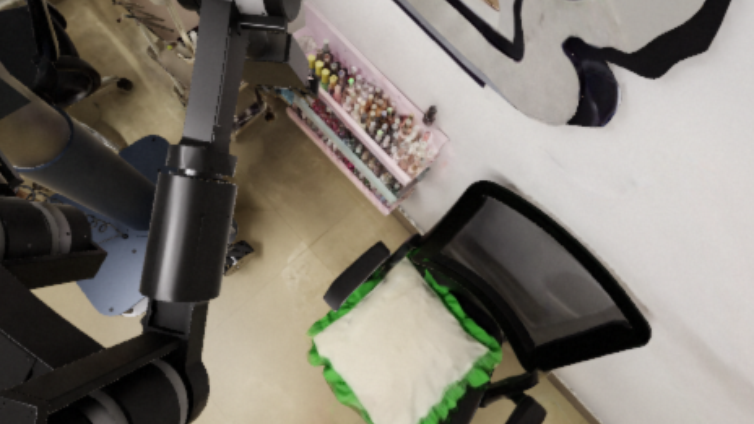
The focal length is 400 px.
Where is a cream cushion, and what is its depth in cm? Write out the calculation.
Location: (413, 380)
Endpoints: (351, 407), (457, 303)
Apparent span = √((457 − 351)² + (407 − 303)²) = 148 px
Actual span ≈ 43.0 cm
Distance from the camera = focal length × actual span ÷ apparent span = 400 × 43.0 ÷ 148 = 116.2 cm
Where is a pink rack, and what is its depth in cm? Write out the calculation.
Location: (363, 65)
Endpoints: (305, 11), (441, 147)
Apparent span = √((441 − 305)² + (147 − 11)²) = 192 px
Actual span ≈ 54.7 cm
Distance from the camera = focal length × actual span ÷ apparent span = 400 × 54.7 ÷ 192 = 114.0 cm
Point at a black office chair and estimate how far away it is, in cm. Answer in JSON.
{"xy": [494, 250], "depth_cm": 100.5}
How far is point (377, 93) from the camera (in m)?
1.068
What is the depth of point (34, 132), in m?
0.748
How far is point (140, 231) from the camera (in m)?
1.331
